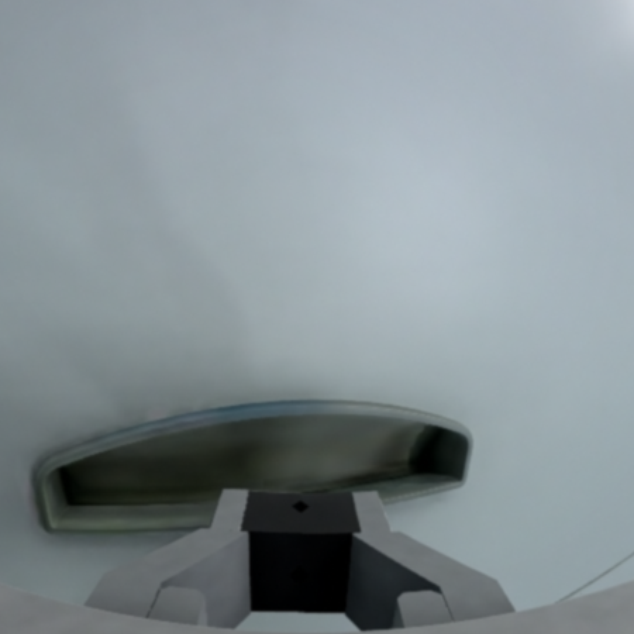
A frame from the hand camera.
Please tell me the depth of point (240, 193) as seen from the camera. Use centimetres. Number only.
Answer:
9.1
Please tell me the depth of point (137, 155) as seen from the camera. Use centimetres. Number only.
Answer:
8.2
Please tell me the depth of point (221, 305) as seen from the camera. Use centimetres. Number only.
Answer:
9.3
